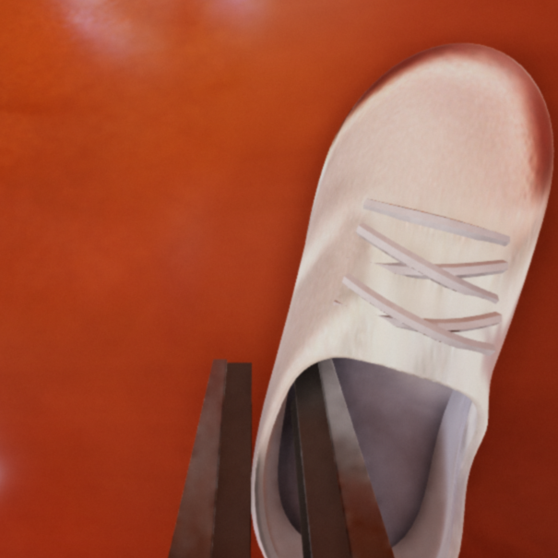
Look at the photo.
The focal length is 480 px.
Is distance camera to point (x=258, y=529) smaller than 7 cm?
no
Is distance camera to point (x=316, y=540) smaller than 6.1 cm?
no
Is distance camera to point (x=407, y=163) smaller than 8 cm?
no
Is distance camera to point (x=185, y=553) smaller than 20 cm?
yes
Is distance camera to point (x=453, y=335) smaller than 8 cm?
no
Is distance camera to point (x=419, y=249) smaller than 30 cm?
yes
